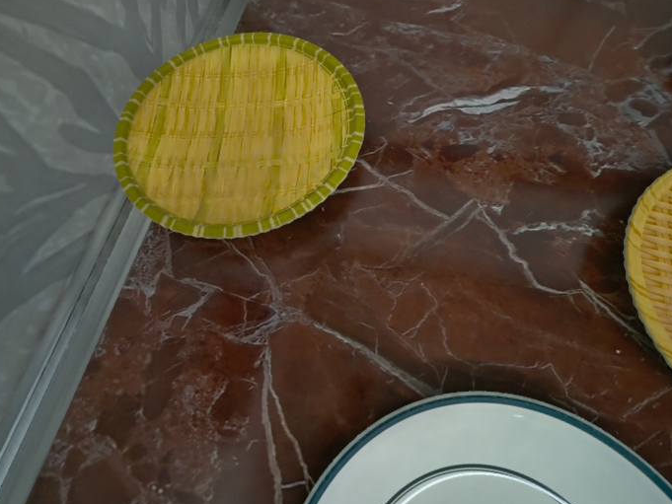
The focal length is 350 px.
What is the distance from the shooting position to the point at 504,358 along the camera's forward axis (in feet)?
0.671

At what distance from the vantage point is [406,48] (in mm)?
294

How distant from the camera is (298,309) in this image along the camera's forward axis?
0.725ft

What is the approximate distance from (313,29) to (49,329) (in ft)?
1.080

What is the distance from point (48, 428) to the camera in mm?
247

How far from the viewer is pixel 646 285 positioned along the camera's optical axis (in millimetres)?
194

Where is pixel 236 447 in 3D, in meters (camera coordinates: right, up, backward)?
(-0.055, -0.107, -0.196)

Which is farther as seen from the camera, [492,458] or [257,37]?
[257,37]

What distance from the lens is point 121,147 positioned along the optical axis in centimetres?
24.4

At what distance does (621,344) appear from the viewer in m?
0.204

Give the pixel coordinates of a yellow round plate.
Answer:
(225, 126)

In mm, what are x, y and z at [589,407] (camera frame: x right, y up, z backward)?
(137, -84, -194)

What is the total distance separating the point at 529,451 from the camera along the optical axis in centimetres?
17.8

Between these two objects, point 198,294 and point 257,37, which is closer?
point 198,294

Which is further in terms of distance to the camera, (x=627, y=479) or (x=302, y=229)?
(x=302, y=229)

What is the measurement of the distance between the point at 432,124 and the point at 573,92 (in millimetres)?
113

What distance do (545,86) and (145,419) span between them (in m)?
0.360

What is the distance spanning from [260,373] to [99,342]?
0.104 metres
